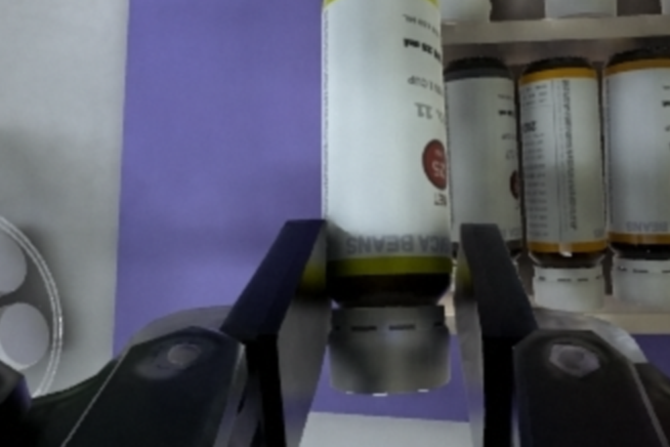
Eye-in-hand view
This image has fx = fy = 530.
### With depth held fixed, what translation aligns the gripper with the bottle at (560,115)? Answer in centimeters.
4.9 centimetres right, then 1.6 centimetres up.

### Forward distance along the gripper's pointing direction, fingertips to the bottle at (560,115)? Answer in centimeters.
Approx. 6.9 centimetres.

